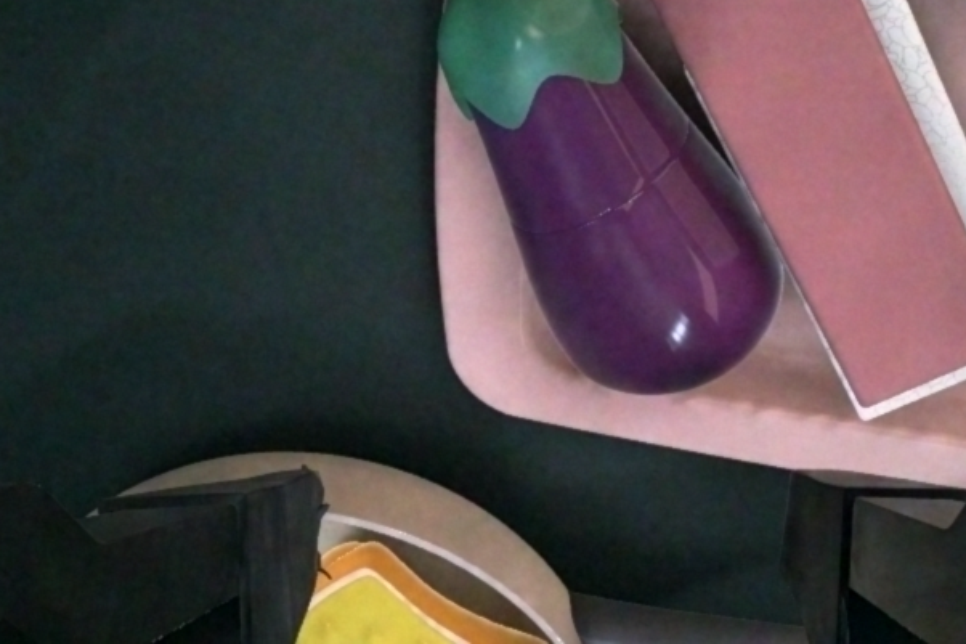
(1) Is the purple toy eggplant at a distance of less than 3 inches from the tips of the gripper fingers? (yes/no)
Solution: Yes.
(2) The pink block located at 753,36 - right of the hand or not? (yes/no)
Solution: Yes.
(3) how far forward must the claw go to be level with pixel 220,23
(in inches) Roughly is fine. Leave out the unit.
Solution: 3
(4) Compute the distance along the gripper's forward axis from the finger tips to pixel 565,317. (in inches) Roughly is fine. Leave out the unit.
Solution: 2
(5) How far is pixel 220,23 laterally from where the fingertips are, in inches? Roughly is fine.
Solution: left: 2
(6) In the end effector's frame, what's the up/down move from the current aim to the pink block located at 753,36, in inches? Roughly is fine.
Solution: up: 2
